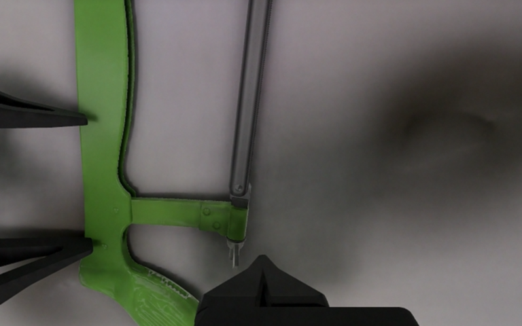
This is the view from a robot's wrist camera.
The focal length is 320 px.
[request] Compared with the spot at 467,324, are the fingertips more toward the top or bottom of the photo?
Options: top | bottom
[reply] top
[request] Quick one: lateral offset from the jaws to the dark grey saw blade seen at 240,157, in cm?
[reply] Left: 1.2cm
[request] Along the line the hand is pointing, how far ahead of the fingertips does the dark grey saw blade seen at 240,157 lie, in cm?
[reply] 0.6cm
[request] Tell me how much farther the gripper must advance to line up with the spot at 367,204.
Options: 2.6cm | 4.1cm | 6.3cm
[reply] 2.6cm
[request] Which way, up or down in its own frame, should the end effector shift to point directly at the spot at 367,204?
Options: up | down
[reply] up
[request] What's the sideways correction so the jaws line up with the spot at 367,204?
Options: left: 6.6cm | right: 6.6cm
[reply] right: 6.6cm
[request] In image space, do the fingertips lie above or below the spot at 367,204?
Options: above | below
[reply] below
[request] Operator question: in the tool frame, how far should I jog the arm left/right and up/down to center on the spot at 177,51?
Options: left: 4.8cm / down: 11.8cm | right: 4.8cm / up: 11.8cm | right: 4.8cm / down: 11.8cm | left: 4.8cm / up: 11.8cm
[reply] left: 4.8cm / up: 11.8cm
